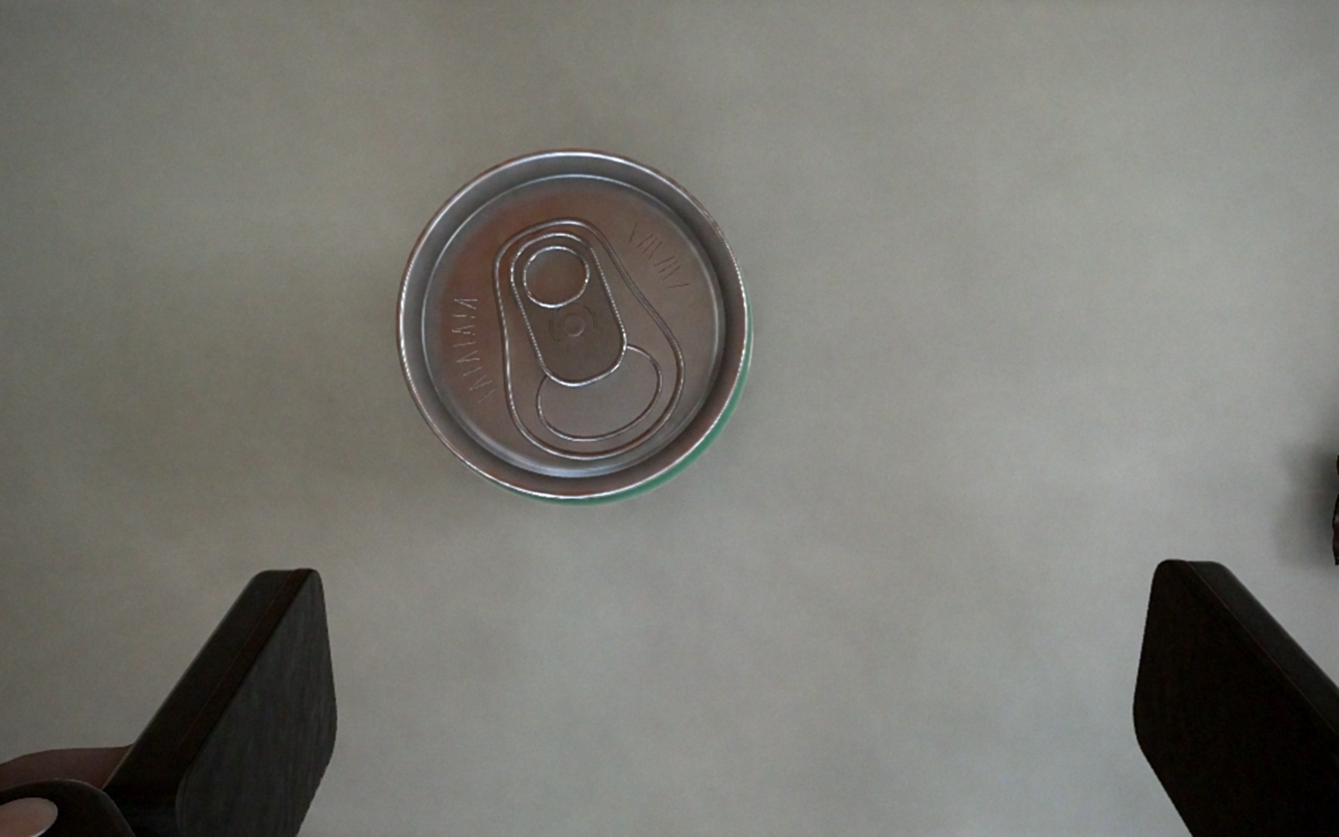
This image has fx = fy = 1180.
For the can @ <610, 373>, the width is 55 millimetres.
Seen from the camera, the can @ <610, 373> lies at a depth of 182 millimetres.
